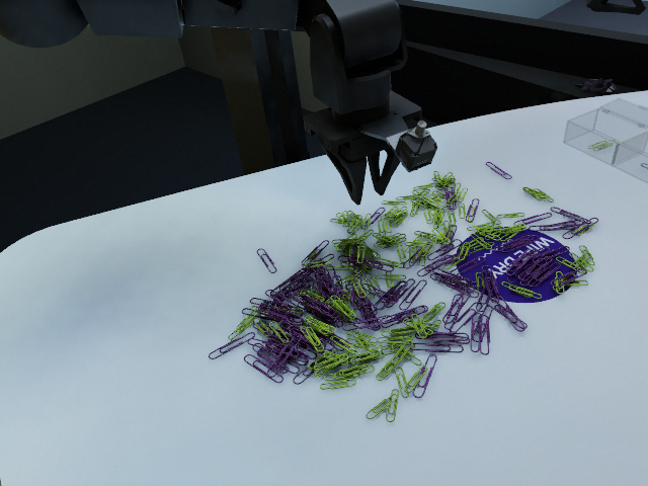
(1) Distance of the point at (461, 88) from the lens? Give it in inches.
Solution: 75.4
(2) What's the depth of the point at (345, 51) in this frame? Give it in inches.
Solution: 17.8
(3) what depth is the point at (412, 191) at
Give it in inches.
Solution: 27.0
